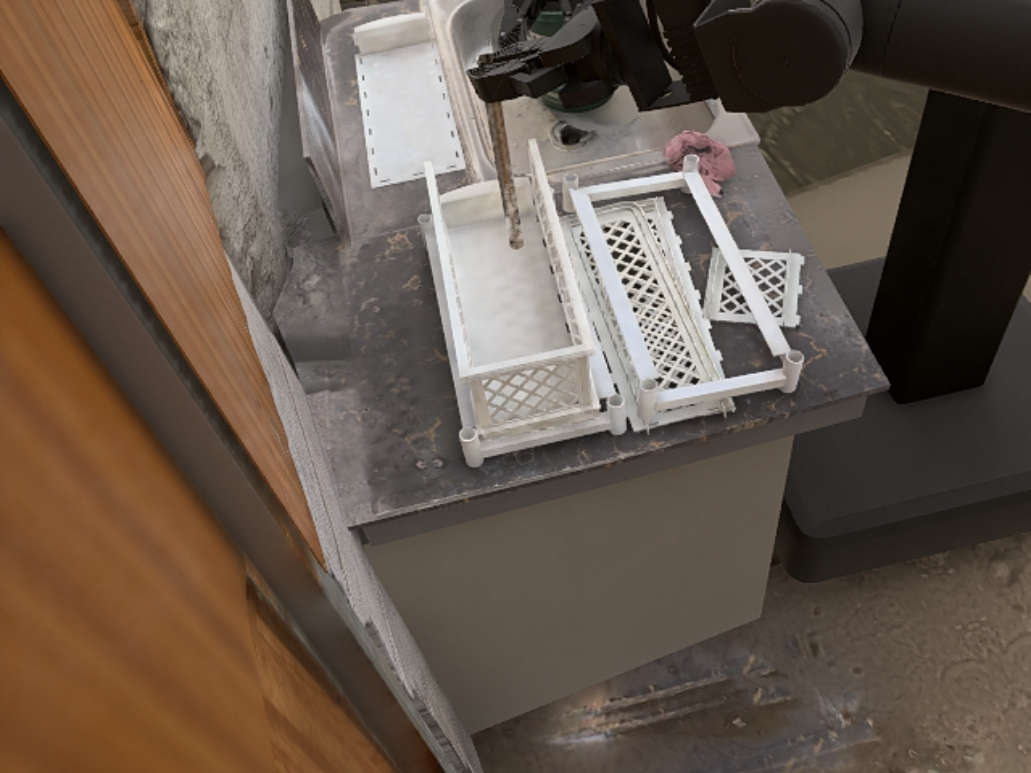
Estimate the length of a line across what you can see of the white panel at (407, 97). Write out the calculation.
Real span: about 14.3 cm
Opposite edges: (361, 107), (446, 89)
Apparent span = sqrt((446 - 361)^2 + (107 - 89)^2) = 87 px
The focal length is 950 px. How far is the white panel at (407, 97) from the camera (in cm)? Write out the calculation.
Distance = focal length * real span / apparent span = 950 * 14.3 / 87 = 156.1 cm
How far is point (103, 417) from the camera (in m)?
0.460
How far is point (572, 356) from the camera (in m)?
0.993
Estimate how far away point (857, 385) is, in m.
1.102
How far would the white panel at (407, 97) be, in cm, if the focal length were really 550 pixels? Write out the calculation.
Distance = focal length * real span / apparent span = 550 * 14.3 / 87 = 90.4 cm
